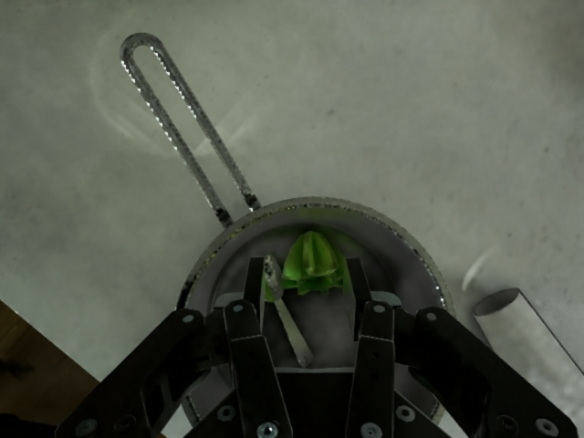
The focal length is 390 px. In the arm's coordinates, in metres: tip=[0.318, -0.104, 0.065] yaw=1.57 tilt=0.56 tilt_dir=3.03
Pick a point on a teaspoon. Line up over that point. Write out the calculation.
Teaspoon: at (275, 283)
Going straight down, the gripper lands at: (291, 271)
Offset right in the image ≈ -0.011 m
Offset up in the image ≈ -0.011 m
Image right, in the arm's axes = (cos(yaw), sin(yaw)) = (cos(1.57), sin(1.57)) = (0.001, 1.000)
Image up, in the arm's axes = (-sin(yaw), cos(yaw)) = (-1.000, 0.001)
Move = offset right × image right + offset up × image up = -0.011 × (0.001, 1.000) + (-0.011) × (-1.000, 0.001) = (0.011, -0.011) m
New position = tip + move = (0.318, -0.104) + (0.011, -0.011) = (0.329, -0.115) m
Length of the move = √(0.011² + (-0.011)²) = 0.016 m
Already lined up (within 0.02 m)? 0.016 < 0.02, so yes
